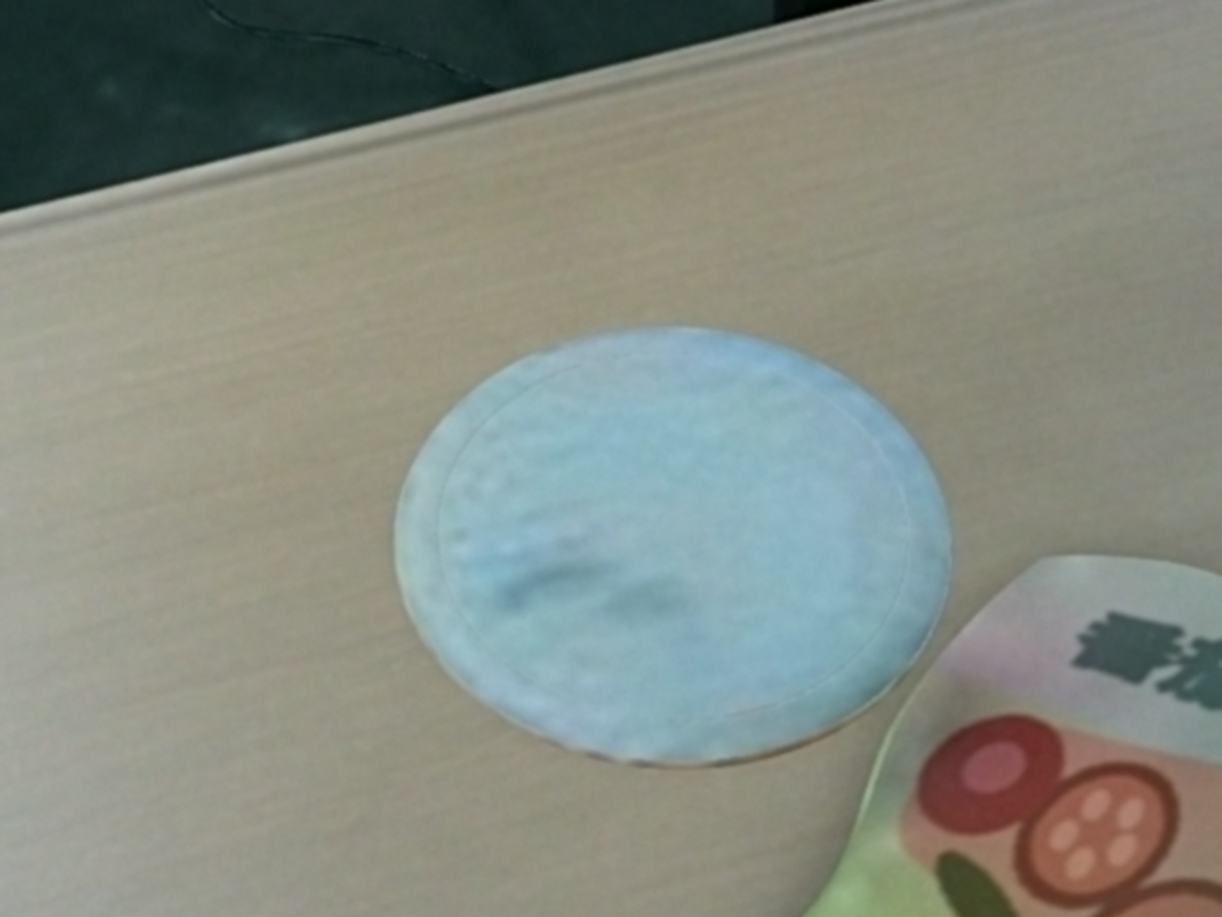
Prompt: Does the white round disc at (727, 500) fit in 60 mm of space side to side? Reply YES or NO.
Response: NO

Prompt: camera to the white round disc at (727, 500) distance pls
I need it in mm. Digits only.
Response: 329

